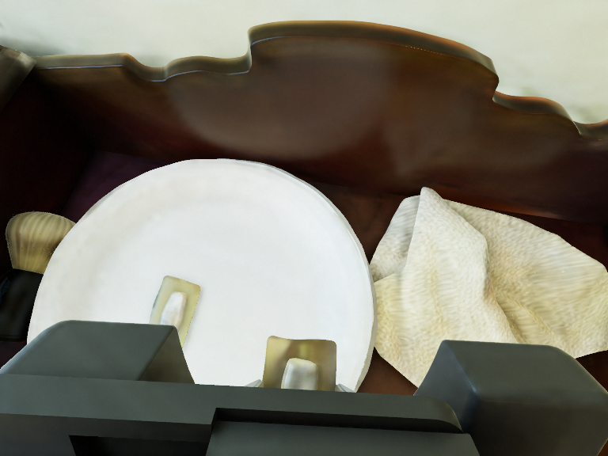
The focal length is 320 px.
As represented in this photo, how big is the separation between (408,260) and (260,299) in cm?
12.3

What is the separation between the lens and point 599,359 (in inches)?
10.60

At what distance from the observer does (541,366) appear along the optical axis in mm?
46

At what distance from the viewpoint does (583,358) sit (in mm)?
269

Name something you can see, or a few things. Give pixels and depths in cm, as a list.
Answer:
- white plate (340, 218): 27.9 cm

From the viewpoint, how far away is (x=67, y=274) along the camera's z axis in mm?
252

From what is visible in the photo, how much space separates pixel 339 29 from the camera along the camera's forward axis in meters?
0.196

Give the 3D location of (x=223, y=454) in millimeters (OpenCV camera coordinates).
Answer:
(-8, 23, 33)

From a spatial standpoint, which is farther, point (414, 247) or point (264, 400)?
point (414, 247)

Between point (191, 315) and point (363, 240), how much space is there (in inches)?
6.56

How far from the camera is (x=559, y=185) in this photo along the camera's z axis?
0.276 metres

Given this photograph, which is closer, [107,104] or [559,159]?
[559,159]

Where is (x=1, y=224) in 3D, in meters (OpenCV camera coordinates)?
(-0.244, -0.003, 0.260)

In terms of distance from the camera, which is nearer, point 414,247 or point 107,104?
point 414,247

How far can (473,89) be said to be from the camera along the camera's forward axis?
0.208 metres

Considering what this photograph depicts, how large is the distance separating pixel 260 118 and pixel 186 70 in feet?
0.209

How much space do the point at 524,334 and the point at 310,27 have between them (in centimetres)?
28.2

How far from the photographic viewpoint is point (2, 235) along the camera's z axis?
0.862ft
